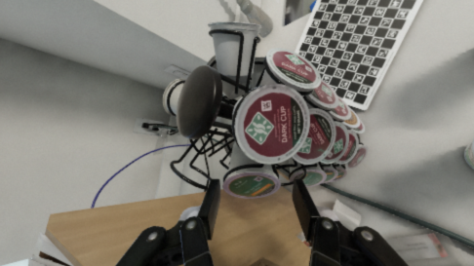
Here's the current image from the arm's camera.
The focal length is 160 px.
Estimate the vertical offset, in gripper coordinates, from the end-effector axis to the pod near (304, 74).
9.3 cm up
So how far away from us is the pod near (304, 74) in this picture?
12.6 cm
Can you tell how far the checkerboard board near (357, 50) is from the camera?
34.2 cm
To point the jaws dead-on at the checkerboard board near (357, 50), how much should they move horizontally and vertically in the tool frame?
22.8 cm to the right and 13.8 cm up
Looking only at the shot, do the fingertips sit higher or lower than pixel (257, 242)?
higher
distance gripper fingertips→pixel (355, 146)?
16.9 cm
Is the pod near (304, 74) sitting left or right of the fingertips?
right
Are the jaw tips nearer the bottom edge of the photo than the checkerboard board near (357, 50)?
yes
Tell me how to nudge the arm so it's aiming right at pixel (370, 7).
25.2 cm to the right and 22.5 cm up
